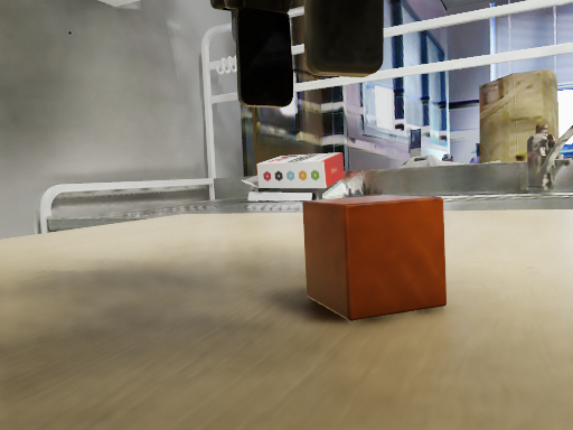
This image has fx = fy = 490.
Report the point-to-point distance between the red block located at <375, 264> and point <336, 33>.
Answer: Just about 7.5 cm.
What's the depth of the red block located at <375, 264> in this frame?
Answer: 16.2 cm, roughly.
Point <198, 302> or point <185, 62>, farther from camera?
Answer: It would be point <185, 62>.
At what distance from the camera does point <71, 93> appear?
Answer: The camera is 102.6 cm from point <71, 93>.
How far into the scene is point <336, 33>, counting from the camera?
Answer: Point <336, 33> sits about 13.1 cm away.
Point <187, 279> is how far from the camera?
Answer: It's 24.8 cm away.
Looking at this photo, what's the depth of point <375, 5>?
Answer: 13.4 cm from the camera.
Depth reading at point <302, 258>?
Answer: I'd estimate 29.4 cm.
